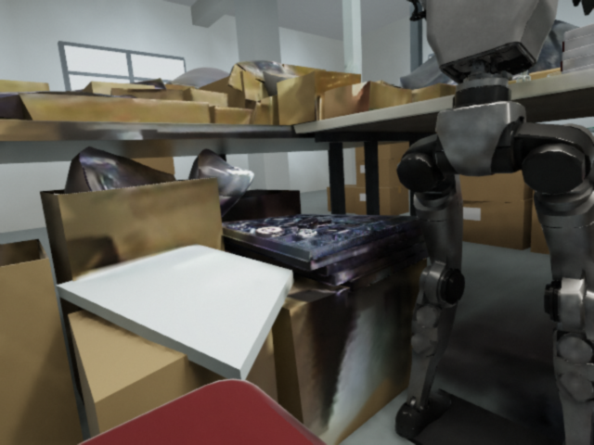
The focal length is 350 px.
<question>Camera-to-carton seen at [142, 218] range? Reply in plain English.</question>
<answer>895 mm.</answer>
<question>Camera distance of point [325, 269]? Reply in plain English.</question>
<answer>Close to 809 mm.</answer>
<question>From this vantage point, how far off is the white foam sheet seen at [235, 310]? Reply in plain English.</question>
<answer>Roughly 629 mm from the viewpoint.</answer>
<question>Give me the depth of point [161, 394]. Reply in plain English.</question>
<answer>Looks like 524 mm.</answer>
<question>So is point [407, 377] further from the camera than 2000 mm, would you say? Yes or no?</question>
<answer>No</answer>
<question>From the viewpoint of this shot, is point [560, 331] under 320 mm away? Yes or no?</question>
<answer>No</answer>
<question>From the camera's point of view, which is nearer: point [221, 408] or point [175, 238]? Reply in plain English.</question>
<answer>The closer one is point [221, 408].</answer>
